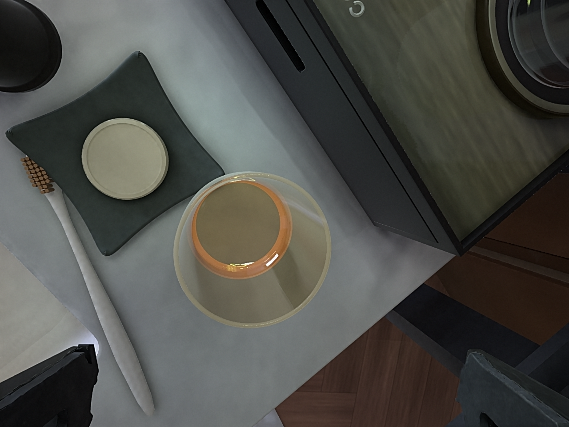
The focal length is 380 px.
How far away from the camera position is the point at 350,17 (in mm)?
159

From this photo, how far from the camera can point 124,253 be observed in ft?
0.779

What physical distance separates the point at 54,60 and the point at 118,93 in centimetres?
3.9

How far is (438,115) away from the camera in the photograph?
0.569 feet

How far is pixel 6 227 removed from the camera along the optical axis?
222 mm

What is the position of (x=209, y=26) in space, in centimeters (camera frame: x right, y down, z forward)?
(-4.5, -11.3, 23.1)

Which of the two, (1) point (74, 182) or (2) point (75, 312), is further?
(2) point (75, 312)

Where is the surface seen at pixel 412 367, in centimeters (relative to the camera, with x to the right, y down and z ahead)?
(41.4, 49.7, 123.6)

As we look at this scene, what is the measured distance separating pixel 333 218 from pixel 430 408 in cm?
127.9

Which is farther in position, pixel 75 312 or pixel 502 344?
pixel 502 344

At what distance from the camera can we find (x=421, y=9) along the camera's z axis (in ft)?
0.542

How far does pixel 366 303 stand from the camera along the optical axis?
0.277 meters

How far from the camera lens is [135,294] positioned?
242 mm

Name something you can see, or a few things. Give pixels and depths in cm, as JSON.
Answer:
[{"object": "amber glass", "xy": [226, 267], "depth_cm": 23.7}, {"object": "round soap bar", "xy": [112, 148], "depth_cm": 20.8}, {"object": "white toothbrush", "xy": [127, 357], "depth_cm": 24.0}]

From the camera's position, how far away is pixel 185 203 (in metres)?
0.241

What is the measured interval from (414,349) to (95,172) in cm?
123.4

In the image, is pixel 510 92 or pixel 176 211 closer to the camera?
pixel 510 92

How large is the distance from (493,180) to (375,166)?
56mm
